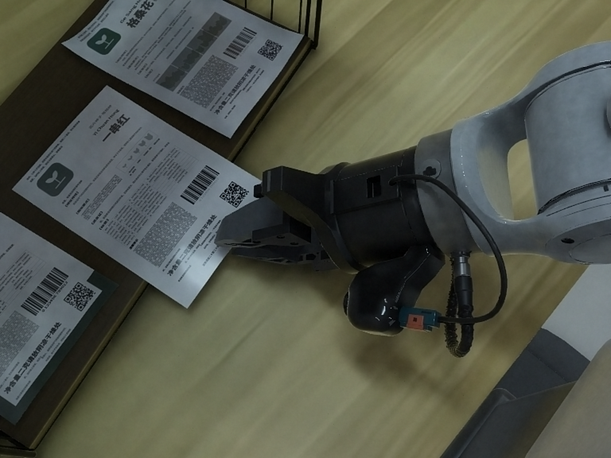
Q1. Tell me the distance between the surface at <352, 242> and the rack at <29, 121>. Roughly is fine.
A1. 12 inches.

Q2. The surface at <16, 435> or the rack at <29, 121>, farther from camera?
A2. The rack at <29, 121>.

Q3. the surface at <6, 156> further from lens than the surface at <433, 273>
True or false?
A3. True.

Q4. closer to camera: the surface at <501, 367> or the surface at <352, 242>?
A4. The surface at <352, 242>.

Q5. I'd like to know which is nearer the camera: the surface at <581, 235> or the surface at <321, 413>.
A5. The surface at <581, 235>.

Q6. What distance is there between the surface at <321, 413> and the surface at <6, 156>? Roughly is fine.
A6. 12 inches.

